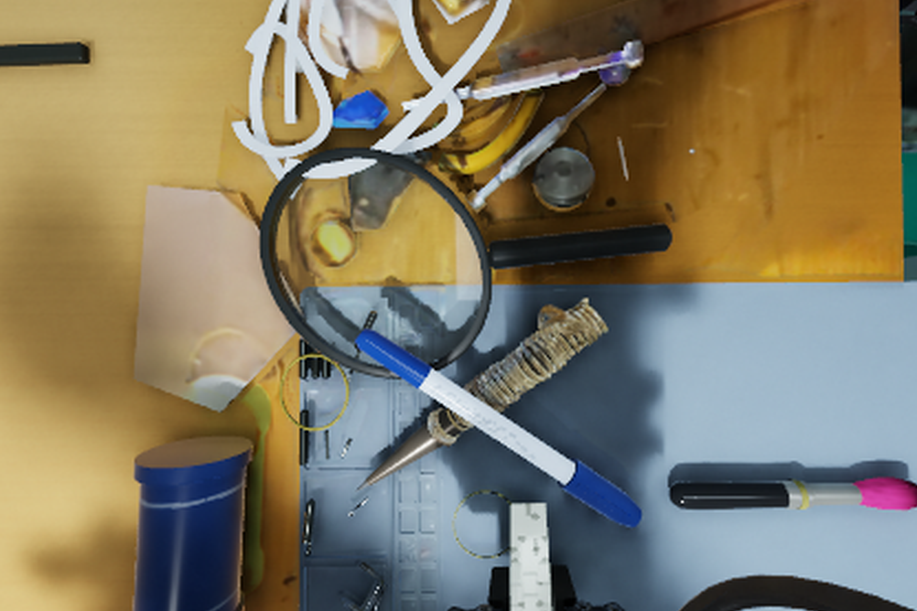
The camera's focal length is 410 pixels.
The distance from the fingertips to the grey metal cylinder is 17.4 centimetres.
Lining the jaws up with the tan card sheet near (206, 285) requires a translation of 14.4 centimetres to the left and 12.1 centimetres up.
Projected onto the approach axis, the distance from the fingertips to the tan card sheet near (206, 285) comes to 1.4 centimetres.
